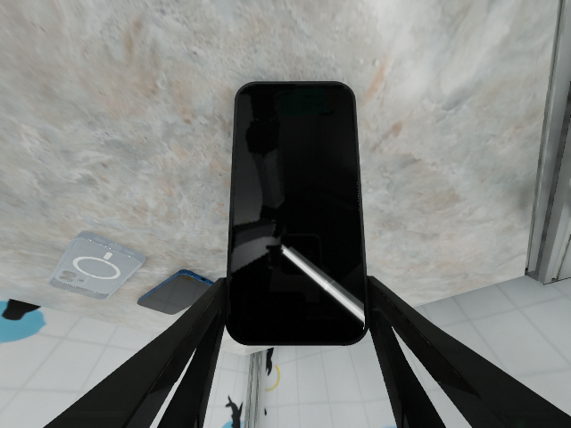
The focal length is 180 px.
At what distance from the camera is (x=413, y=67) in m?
0.130

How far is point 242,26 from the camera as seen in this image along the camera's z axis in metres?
0.114

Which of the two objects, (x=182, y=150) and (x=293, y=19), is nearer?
(x=293, y=19)

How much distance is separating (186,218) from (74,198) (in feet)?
0.351

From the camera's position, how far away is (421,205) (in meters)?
0.212

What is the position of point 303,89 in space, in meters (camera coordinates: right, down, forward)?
(0.011, -0.076, 0.112)

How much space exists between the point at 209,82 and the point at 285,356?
703mm

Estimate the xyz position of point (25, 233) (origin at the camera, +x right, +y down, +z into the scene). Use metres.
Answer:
(-0.307, 0.023, 0.217)

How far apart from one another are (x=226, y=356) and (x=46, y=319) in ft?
1.374

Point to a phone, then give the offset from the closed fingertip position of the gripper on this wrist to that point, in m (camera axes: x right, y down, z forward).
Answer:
(170, 289), offset (-0.189, 0.082, 0.191)

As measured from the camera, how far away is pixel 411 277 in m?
0.315

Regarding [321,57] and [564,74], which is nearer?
[321,57]

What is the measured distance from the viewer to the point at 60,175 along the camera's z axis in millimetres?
172

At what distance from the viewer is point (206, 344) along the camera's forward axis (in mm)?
83

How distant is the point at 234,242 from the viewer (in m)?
0.098

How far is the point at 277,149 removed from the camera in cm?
10.6

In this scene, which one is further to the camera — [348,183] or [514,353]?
[514,353]

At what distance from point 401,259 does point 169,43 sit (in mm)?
347
